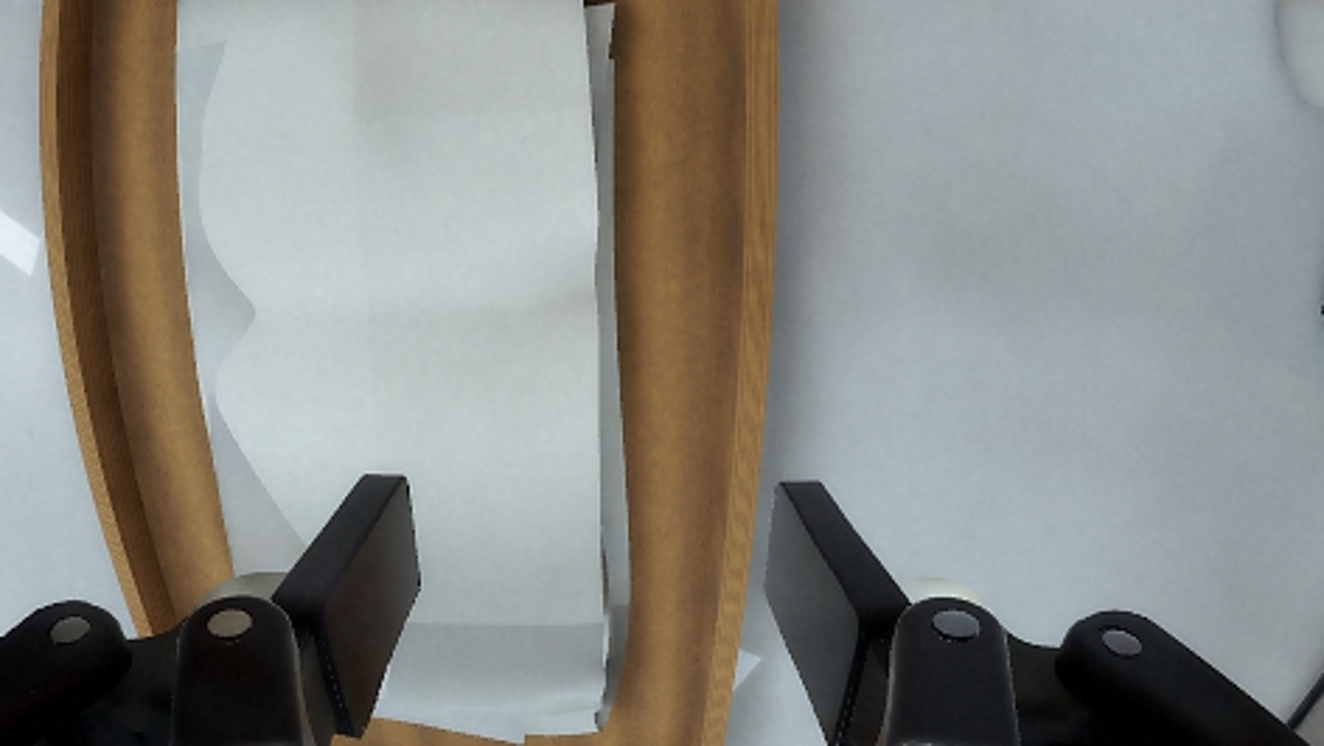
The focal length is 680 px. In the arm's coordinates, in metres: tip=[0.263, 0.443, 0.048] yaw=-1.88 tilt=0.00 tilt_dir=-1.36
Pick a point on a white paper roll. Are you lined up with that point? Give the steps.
White paper roll: pixel (1297, 68)
Spot straight below the gripper: (591, 394)
Gap right in the picture ≈ 0.292 m
Gap up in the picture ≈ 0.132 m
Picture right, in the arm's axes = (cos(yaw), sin(yaw)) = (cos(-1.88), sin(-1.88)) = (-0.304, -0.953)
Picture up, in the arm's axes = (-sin(yaw), cos(yaw)) = (0.953, -0.304)
Move = gap right × picture right + gap up × picture up = 0.292 × (-0.304, -0.953) + 0.132 × (0.953, -0.304) = (0.037, -0.318) m
Target = tip + move = (0.263, 0.443) + (0.037, -0.318) = (0.300, 0.125) m
Length of the move = √(0.037² + (-0.318)²) = 0.320 m
Lined up (within 0.02 m)? 0.320 ≥ 0.02, so no
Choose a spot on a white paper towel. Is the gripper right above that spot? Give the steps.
White paper towel: pixel (338, 265)
Spot straight below the gripper: (591, 394)
Gap right in the picture ≈ -0.065 m
Gap up in the picture ≈ 0.034 m
Picture right, in the arm's axes = (cos(yaw), sin(yaw)) = (cos(-1.88), sin(-1.88)) = (-0.304, -0.953)
Picture up, in the arm's axes = (-sin(yaw), cos(yaw)) = (0.953, -0.304)
Move = gap right × picture right + gap up × picture up = -0.065 × (-0.304, -0.953) + 0.034 × (0.953, -0.304) = (0.052, 0.052) m
Target = tip + move = (0.263, 0.443) + (0.052, 0.052) = (0.315, 0.495) m
Length of the move = √(0.052² + 0.052²) = 0.074 m
Lined up (within 0.02 m)? 0.074 ≥ 0.02, so no
